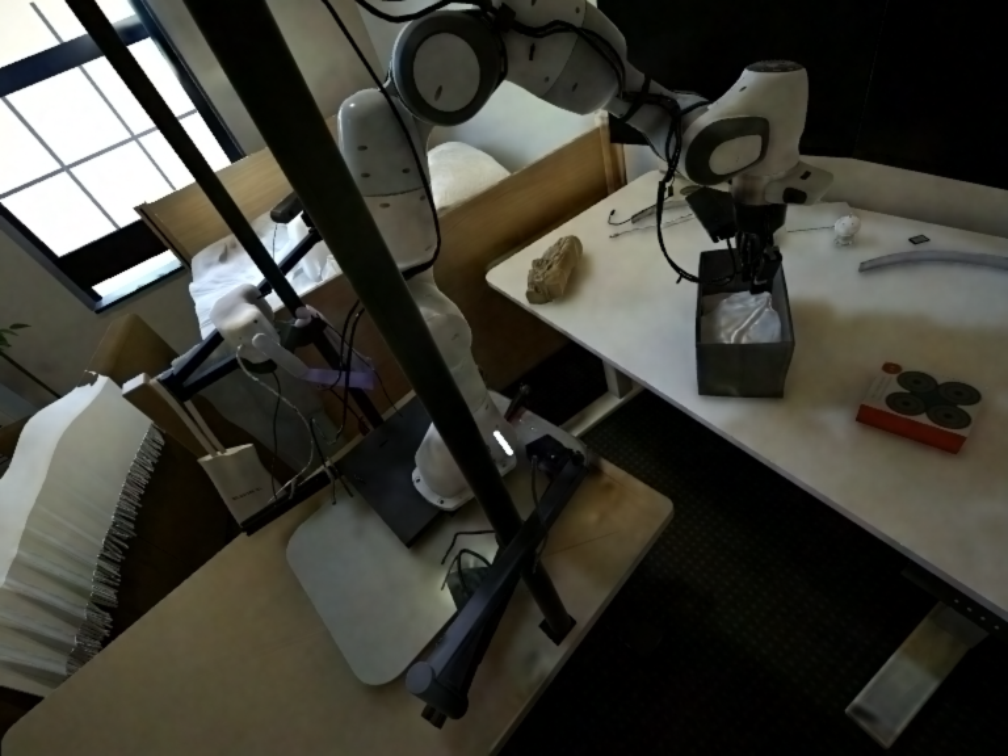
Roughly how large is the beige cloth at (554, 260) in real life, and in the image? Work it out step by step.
Actual size ≈ 20.9 cm
Edge pixels: (535, 304), (567, 235)
Size in the image = sqrt((567 - 535)^2 + (304 - 235)^2) = 76 px
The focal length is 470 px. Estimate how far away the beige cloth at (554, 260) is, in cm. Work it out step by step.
Depth = focal length * actual size / size in the image = 470 * 20.9 / 76 = 129.2 cm
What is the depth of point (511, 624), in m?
0.728
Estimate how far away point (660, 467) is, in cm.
168.9
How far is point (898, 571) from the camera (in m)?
1.269
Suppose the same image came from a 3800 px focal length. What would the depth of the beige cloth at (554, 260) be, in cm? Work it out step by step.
Depth = focal length * actual size / size in the image = 3800 * 20.9 / 76 = 1045.0 cm
